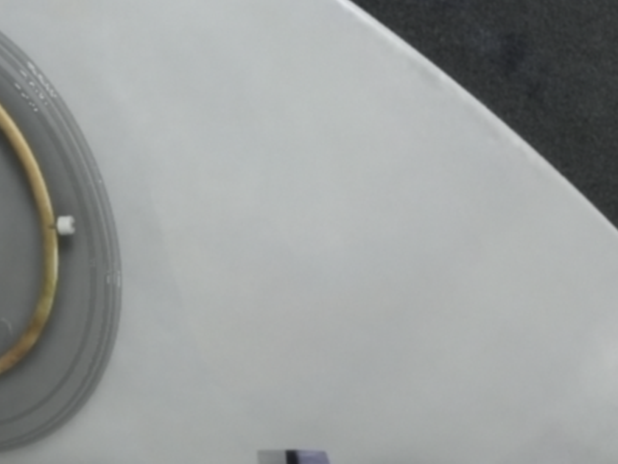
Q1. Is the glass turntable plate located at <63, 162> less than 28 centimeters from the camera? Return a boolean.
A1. true

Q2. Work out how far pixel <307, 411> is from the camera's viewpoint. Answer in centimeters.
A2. Roughly 27.2 centimeters from the viewpoint.

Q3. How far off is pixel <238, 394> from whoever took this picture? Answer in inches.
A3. 10.4 inches, roughly.

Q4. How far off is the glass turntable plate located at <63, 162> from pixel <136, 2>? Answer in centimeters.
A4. About 7.6 centimeters, straight-line.

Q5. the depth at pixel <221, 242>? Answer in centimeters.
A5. Roughly 23.8 centimeters.

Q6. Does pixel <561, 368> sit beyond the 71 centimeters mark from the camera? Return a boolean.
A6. false

